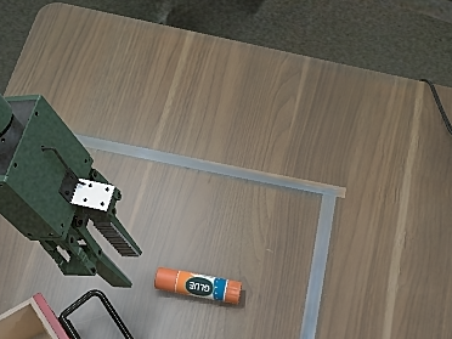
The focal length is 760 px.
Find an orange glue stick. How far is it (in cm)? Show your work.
Location: (222, 289)
Edges: (176, 281), (240, 293)
Size in pixels = √((240 − 176)² + (293 − 281)²) = 65 px
True size ≈ 7.9 cm
Depth = focal length × true size ÷ size in pixels = 760 × 7.9 ÷ 65 = 92.4 cm
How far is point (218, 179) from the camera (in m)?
1.008
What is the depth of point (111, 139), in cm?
101.9
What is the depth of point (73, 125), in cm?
102.3
